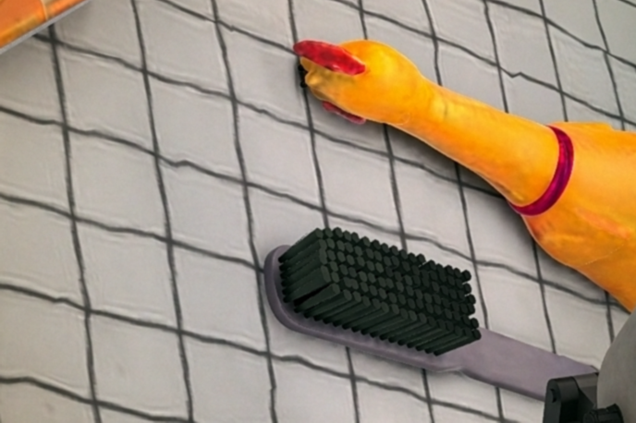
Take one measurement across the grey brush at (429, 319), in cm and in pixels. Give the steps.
True size ≈ 4.3 cm
Edges: (416, 366), (444, 267)
Size in pixels = √((444 - 416)² + (366 - 267)²) = 103 px
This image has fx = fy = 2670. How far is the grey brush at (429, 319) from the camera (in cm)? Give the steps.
Distance from the camera = focal length · true size / size in pixels = 2670 · 4.3 / 103 = 111.5 cm
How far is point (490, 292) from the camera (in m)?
1.18
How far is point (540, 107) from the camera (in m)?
1.28
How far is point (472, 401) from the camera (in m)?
1.14
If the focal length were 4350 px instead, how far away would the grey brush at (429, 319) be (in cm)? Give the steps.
Distance from the camera = focal length · true size / size in pixels = 4350 · 4.3 / 103 = 181.6 cm
